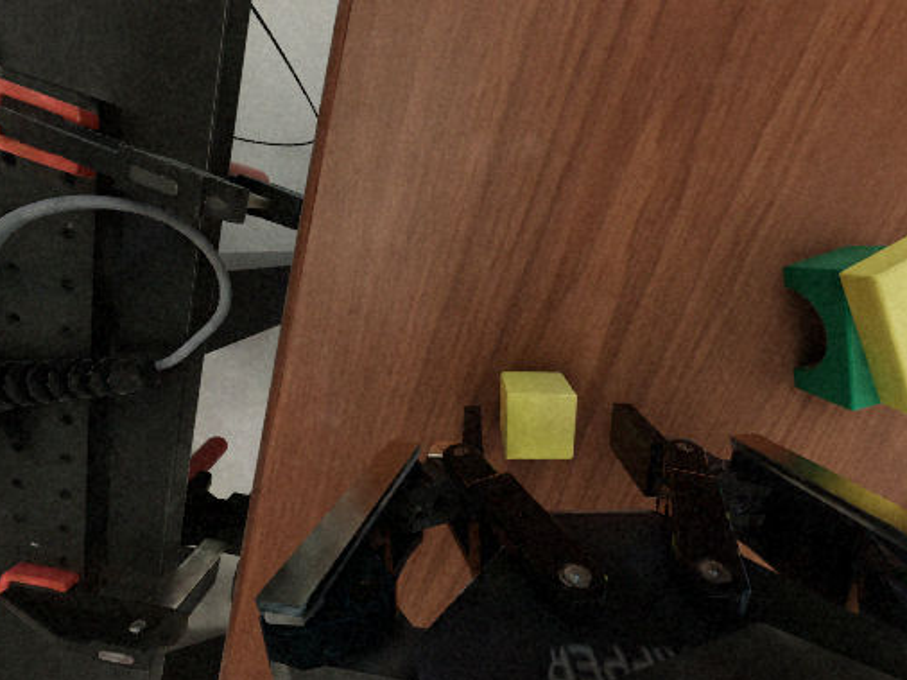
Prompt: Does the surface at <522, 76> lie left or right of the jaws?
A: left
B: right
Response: A

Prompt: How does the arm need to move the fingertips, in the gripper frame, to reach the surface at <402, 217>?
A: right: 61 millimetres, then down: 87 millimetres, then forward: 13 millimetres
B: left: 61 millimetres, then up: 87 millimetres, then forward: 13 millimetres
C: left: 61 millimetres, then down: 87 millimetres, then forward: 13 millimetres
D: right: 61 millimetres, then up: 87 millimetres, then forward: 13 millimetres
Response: B

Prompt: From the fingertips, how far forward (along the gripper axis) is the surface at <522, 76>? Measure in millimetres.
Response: 14 millimetres

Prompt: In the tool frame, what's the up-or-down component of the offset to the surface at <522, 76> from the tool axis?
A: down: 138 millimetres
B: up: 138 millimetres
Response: B

